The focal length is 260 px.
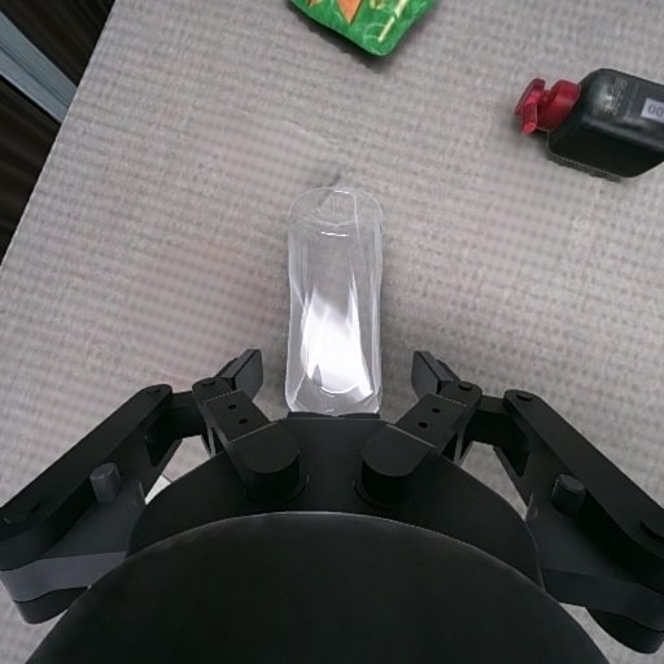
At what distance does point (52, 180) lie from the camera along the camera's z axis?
21.6 cm

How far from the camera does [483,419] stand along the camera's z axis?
9.6cm

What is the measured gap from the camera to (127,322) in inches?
8.25

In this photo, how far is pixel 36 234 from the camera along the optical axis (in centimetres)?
21.4

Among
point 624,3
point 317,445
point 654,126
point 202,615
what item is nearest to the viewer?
point 202,615

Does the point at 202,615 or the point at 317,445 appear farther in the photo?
the point at 317,445

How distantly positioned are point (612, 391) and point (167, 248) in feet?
1.192

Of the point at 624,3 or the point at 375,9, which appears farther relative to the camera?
the point at 624,3

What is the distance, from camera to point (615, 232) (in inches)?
7.97

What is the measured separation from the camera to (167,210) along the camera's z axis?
0.212m

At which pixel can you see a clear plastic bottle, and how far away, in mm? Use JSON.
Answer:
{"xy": [336, 353], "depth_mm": 144}

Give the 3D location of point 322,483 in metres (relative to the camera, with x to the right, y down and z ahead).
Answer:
(-0.002, 0.035, 0.061)

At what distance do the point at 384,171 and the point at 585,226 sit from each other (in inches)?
6.38

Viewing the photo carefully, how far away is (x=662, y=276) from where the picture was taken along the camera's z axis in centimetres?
20.0

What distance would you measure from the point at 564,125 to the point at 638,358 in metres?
0.180

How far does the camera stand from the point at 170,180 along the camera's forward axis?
213 millimetres

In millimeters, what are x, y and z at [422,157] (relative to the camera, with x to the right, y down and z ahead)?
(72, -139, 209)

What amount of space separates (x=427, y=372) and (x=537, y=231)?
0.567 feet

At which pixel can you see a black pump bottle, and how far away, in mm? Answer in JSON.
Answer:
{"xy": [592, 109], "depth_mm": 172}
